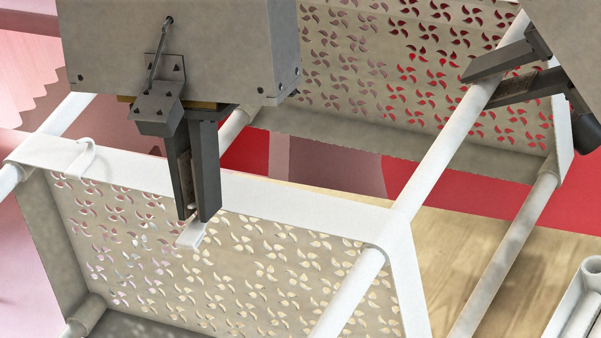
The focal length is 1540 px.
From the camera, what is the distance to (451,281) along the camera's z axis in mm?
1258

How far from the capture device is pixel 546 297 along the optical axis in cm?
122.4

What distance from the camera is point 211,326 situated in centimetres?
125.1

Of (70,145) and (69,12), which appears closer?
(69,12)

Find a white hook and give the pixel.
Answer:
[74,172]

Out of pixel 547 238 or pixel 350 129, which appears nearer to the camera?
pixel 547 238

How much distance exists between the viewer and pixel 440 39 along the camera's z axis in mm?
1308

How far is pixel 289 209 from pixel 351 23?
0.32m

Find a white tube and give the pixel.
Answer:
(585, 311)

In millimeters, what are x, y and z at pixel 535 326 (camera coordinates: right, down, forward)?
(183, 123, 1205)

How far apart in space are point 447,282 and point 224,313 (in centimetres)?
18.4

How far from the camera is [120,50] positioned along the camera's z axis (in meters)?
0.98

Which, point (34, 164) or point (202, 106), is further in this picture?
point (34, 164)

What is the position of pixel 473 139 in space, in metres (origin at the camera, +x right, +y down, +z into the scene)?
(0.154, -0.026, 1.372)

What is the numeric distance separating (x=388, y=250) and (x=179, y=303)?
0.918 feet

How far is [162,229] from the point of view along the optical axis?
1196mm

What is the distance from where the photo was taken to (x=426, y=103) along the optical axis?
1.37m

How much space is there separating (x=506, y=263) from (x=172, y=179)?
34.2 cm

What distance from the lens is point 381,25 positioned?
1.33 metres
